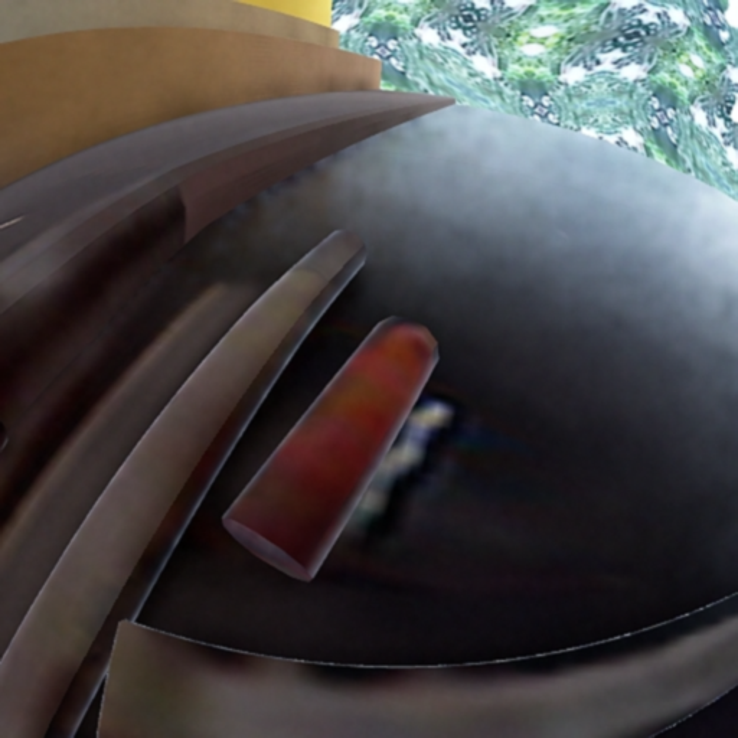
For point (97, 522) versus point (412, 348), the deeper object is point (412, 348).
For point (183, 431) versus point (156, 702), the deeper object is point (183, 431).
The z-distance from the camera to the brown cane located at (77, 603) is 54 millimetres.
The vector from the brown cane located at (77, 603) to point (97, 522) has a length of 20 millimetres.
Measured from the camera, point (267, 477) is 82 millimetres away.
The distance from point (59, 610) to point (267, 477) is 60 millimetres.
